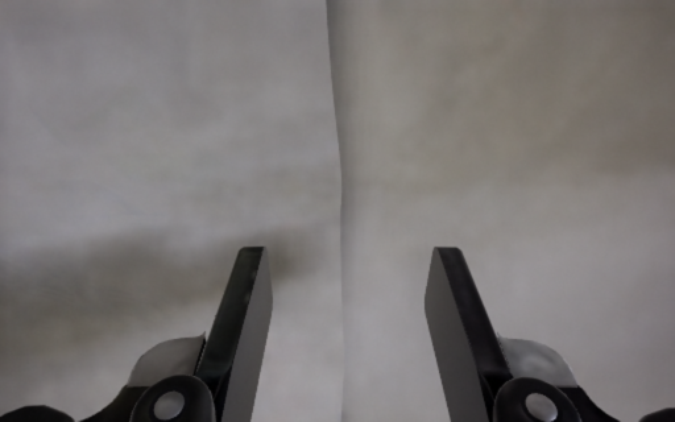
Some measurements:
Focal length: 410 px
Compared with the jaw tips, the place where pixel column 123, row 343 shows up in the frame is lower.
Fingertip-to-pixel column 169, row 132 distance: 0.057 m.
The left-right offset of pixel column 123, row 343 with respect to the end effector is 0.085 m left.
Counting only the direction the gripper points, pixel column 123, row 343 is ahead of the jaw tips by 0.024 m.
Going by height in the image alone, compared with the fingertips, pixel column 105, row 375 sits lower.
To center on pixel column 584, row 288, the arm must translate right.
